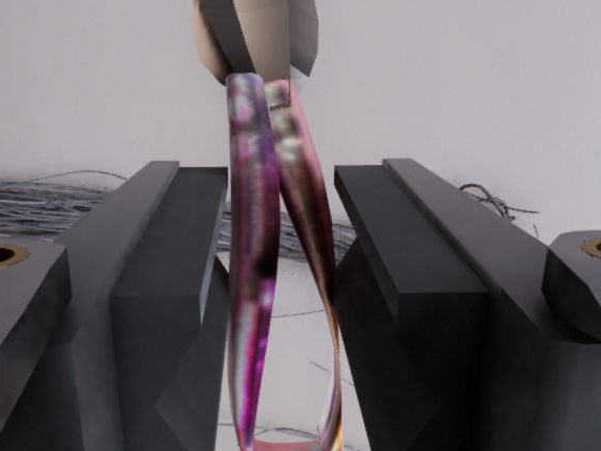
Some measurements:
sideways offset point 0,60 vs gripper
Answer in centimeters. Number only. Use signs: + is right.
-7.4
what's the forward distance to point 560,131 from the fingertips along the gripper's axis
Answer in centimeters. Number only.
9.5
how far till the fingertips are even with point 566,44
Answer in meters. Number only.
0.095
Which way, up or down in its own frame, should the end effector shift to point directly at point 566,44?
up
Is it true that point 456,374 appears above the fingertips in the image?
no
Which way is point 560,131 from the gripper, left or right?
right
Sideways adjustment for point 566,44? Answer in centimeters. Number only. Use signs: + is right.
7.9
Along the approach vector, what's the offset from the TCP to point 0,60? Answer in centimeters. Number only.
9.6
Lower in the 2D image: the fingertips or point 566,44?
the fingertips
